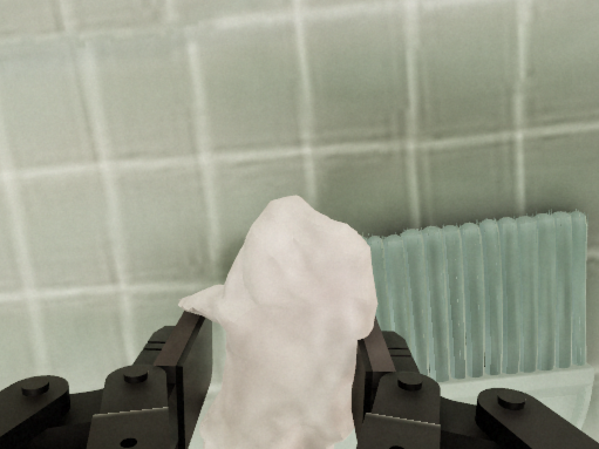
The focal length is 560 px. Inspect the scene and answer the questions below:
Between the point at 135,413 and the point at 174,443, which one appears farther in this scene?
the point at 174,443

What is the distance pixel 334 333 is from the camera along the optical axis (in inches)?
5.34

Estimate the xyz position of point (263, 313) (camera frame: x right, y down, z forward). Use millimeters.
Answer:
(-9, 22, 138)

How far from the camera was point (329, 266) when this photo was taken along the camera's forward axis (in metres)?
0.13

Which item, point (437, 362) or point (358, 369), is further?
point (437, 362)

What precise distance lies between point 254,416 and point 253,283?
0.114ft

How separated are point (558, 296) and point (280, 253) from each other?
0.13 m

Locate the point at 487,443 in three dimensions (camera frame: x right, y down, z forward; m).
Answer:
(0.035, 0.040, 0.103)

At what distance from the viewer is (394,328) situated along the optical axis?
0.699 ft

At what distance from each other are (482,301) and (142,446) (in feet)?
0.52

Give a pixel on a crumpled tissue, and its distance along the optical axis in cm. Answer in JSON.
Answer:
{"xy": [279, 349], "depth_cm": 13.7}

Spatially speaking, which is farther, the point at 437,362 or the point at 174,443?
the point at 437,362

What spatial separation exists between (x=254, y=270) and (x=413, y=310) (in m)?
0.10

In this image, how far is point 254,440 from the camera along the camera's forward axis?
139 millimetres

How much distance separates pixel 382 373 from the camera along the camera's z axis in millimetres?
119

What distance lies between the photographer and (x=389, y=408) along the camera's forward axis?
0.338ft

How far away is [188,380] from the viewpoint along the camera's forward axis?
0.12m

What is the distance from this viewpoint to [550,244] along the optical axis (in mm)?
204
